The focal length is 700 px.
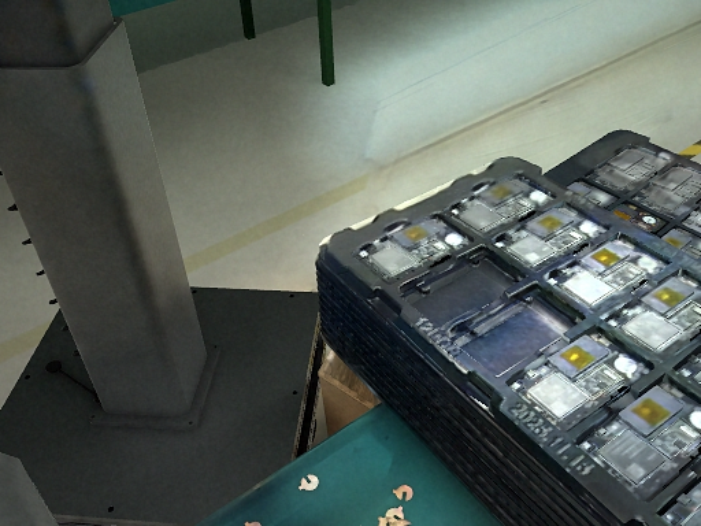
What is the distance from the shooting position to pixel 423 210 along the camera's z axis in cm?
87.5

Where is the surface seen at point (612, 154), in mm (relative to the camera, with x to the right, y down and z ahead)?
(433, -180, 1149)

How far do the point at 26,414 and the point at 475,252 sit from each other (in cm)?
84.9

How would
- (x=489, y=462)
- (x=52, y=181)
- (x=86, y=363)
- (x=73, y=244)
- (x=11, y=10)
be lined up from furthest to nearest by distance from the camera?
(x=86, y=363) → (x=73, y=244) → (x=52, y=181) → (x=11, y=10) → (x=489, y=462)

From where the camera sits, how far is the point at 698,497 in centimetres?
56.4

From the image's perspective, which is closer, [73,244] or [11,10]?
[11,10]

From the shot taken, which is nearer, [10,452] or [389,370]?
[389,370]

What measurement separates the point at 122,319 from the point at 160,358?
0.092 meters

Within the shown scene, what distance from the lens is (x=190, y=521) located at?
1.041 metres

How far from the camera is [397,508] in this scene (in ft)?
2.349

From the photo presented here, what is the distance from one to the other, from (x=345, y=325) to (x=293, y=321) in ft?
1.750

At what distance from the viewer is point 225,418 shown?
3.871 ft

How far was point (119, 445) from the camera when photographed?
1145 millimetres

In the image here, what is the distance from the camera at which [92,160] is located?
837 mm

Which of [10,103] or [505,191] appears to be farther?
[505,191]

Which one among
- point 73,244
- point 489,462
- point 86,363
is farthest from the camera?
point 86,363

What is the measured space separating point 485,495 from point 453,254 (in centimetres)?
26.5

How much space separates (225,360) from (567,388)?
2.506 ft

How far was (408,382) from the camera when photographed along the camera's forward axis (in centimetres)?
75.3

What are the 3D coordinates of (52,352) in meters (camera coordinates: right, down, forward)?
(-0.560, 0.169, 1.306)

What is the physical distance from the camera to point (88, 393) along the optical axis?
1229 mm

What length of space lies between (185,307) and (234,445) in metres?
0.240

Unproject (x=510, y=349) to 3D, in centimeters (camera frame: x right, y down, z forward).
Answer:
(16.5, 9.0, 72.0)
